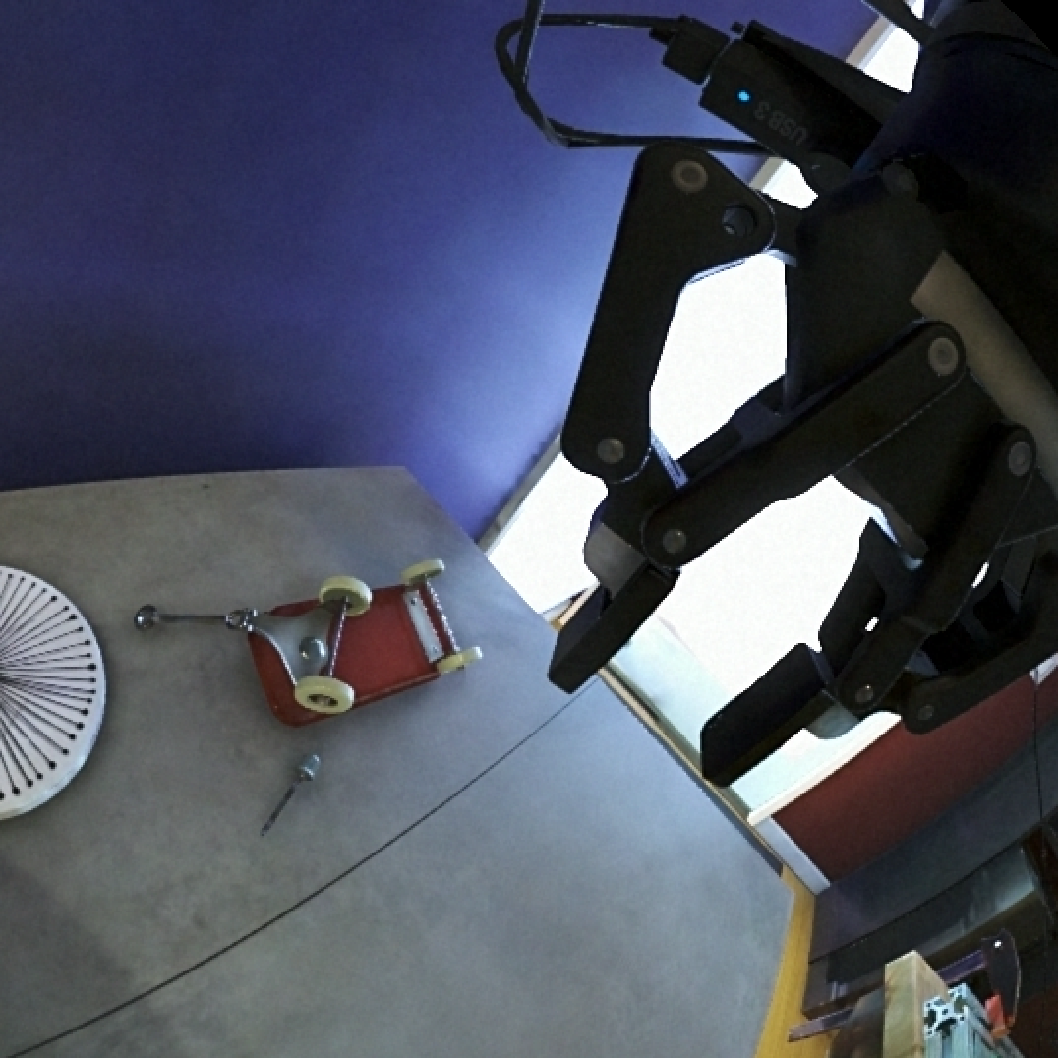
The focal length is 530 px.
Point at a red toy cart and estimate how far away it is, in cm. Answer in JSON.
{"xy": [329, 636], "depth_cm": 20.8}
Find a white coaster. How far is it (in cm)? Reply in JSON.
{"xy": [36, 693], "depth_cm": 13.1}
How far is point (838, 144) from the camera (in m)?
0.10
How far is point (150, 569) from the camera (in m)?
0.21
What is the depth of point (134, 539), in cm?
21.3
